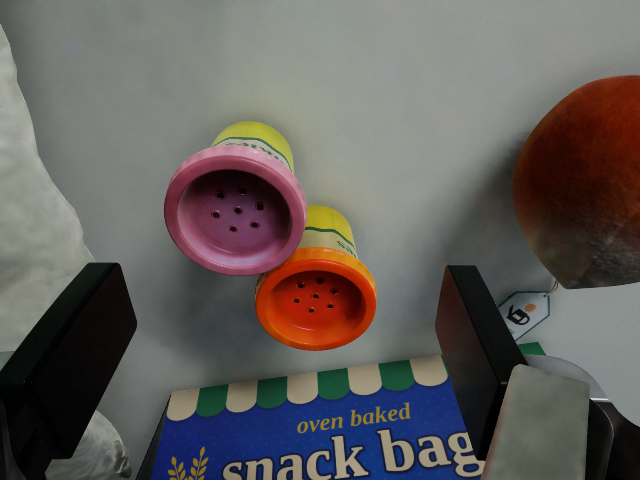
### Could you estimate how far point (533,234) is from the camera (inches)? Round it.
Estimated at 7 in.

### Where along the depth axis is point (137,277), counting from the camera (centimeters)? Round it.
I'd estimate 24 cm.

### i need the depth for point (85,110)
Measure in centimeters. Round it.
Looks like 19 cm.

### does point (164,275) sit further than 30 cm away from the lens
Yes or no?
no

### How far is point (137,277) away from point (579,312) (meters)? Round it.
My estimate is 0.25 m.

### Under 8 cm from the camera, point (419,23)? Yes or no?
no

